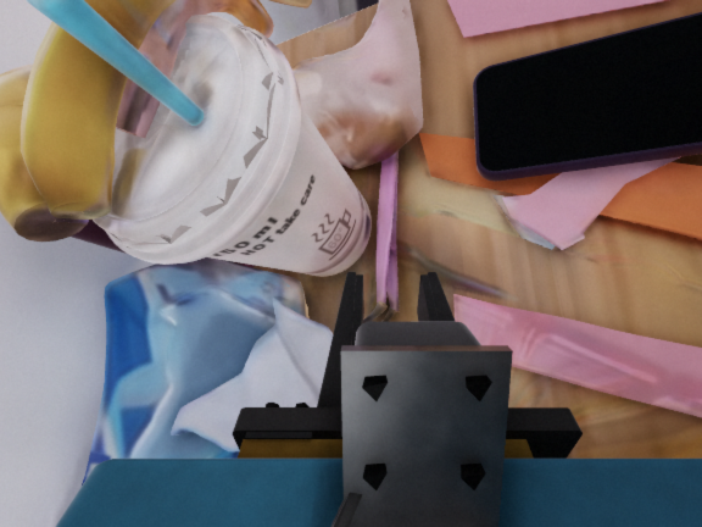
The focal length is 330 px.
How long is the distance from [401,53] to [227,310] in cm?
18.2

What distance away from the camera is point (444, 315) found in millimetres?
120

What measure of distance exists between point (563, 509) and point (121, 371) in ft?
0.658

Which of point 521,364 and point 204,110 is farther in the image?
point 521,364

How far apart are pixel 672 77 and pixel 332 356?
0.196 m

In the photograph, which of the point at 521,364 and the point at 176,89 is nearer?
the point at 176,89

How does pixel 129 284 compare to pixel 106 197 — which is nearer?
pixel 106 197

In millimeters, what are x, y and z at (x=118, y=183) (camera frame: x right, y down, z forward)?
(-76, -26, 114)

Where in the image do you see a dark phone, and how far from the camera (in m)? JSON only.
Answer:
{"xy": [562, 112], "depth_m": 0.158}

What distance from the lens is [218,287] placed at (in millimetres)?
181

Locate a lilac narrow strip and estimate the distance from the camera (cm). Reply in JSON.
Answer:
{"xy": [386, 232], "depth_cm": 18.0}

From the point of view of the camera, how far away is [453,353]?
5.0cm

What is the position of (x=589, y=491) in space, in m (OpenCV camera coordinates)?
(0.047, 0.045, 0.062)

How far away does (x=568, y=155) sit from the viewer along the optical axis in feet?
0.498

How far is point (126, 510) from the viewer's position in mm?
65

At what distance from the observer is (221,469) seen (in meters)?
0.070

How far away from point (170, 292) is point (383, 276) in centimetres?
11.3

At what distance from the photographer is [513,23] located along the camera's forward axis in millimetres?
190

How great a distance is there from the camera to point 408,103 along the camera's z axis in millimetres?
181
